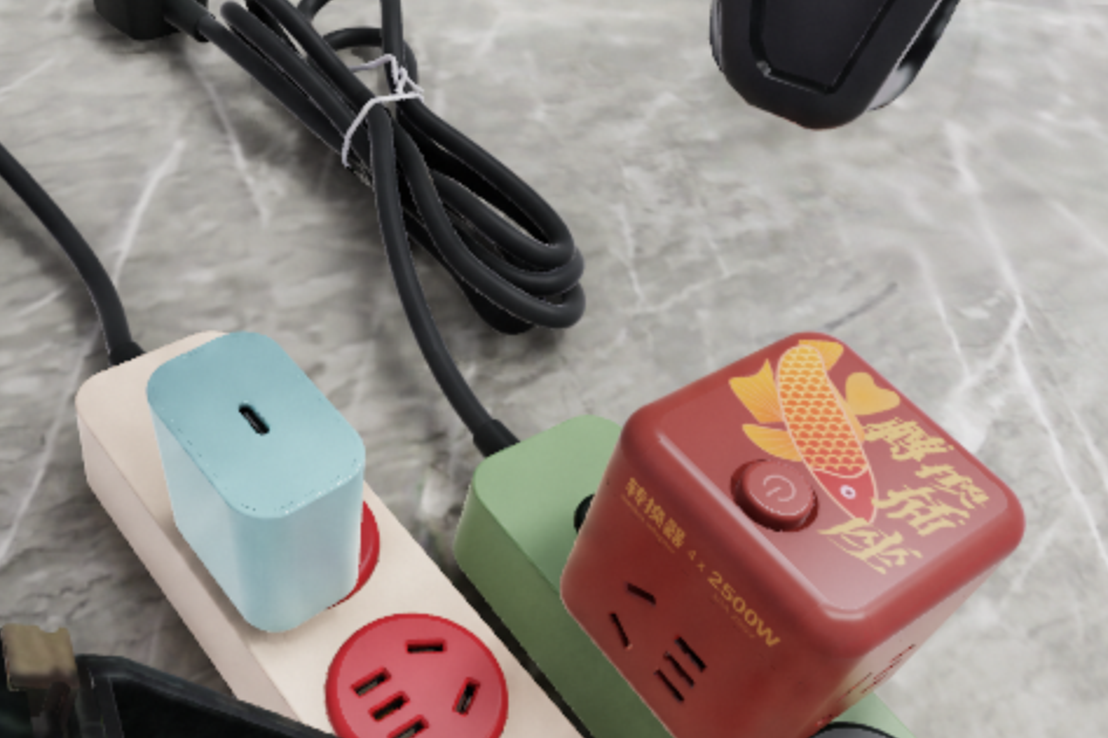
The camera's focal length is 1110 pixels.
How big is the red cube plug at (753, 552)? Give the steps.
Real size: about 7.5 cm
Edge pixels: (625, 681), (908, 398)
Size in pixels = sqrt((908 - 625)^2 + (681 - 398)^2) = 400 px
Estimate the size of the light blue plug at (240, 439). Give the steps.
Real size: about 5.8 cm
Edge pixels: (183, 354), (345, 597)
Size in pixels = sqrt((345 - 183)^2 + (597 - 354)^2) = 292 px
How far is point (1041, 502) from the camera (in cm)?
31.9
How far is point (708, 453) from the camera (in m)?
0.19
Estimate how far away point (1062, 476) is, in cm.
32.7
